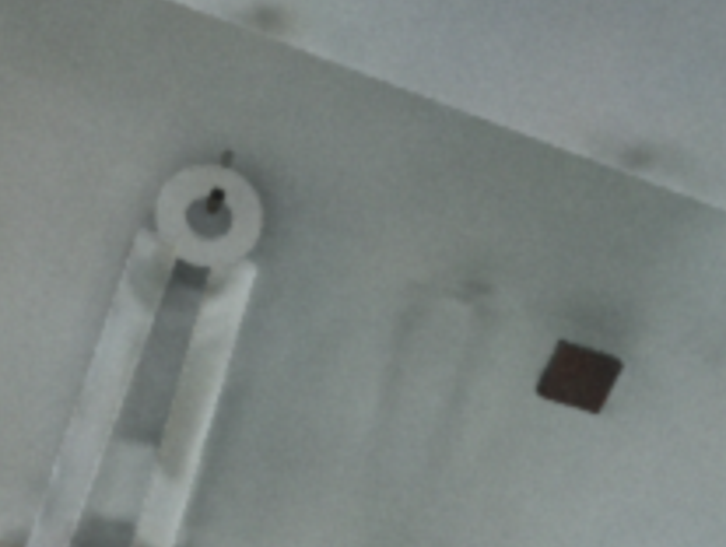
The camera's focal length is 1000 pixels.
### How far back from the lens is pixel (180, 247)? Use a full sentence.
Looking through the camera, pixel (180, 247) is about 235 millimetres away.

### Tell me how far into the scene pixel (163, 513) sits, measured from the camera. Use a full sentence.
Pixel (163, 513) is at a depth of 263 millimetres.

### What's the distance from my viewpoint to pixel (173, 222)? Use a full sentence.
The distance between the lens and pixel (173, 222) is 232 millimetres.

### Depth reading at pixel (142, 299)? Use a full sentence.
Pixel (142, 299) is at a depth of 238 millimetres.

